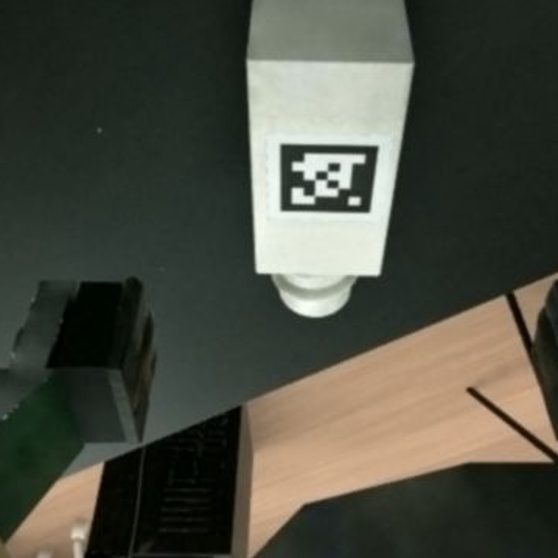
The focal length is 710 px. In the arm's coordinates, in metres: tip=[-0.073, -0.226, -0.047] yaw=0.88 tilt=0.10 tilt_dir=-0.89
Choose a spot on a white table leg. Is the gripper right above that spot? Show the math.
White table leg: pixel (327, 128)
Going straight down, the gripper lands at: (338, 126)
Offset right in the image ≈ -0.002 m
Offset up in the image ≈ -0.001 m
Image right, in the arm's axes = (cos(yaw), sin(yaw)) = (cos(0.88), sin(0.88)) = (0.637, 0.771)
Image up, in the arm's axes = (-sin(yaw), cos(yaw)) = (-0.771, 0.637)
Move = offset right * image right + offset up * image up = -0.002 * (0.637, 0.771) + (-0.001) * (-0.771, 0.637) = (-0.001, -0.002) m
Target = tip + move = (-0.073, -0.226) + (-0.001, -0.002) = (-0.074, -0.228) m
Distance to move = sqrt((-0.001)^2 + (-0.002)^2) = 0.002 m
Lined up (within 0.02 m)? 0.002 < 0.02, so yes
